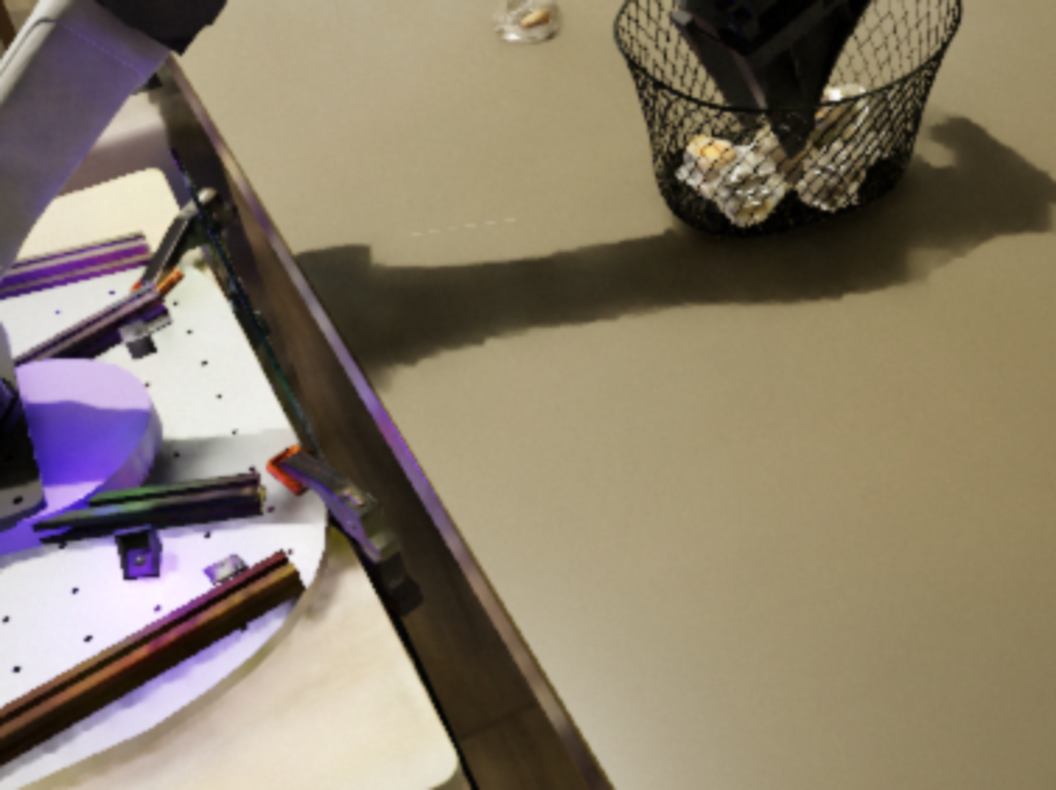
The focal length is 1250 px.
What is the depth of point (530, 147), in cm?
82.9
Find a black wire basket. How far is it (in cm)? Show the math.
Location: (690, 217)
Opposite edges: (644, 119), (921, 119)
Apparent size = 921 - 644 = 277 px
Real size ~ 15.9 cm
Depth = focal length * real size / apparent size = 1250 * 15.9 / 277 = 71.8 cm
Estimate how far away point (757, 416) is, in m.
0.64
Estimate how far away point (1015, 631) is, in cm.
53.4
